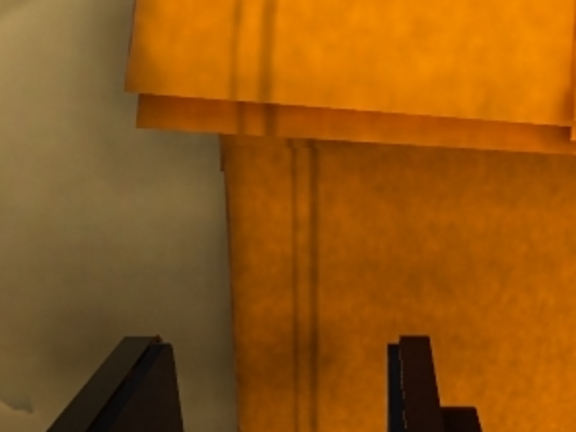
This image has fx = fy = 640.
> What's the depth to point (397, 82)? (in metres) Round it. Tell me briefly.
Point (397, 82) sits 0.09 metres from the camera.
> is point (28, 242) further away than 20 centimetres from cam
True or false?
False
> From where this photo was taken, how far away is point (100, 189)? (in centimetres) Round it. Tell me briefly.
Point (100, 189) is at a depth of 15 centimetres.
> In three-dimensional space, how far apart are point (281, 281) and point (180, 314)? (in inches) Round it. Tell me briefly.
The distance of point (281, 281) from point (180, 314) is about 1 inch.
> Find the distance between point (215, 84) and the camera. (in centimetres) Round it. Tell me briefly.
From the lens, point (215, 84) is about 9 centimetres away.
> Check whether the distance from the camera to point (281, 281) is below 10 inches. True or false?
True
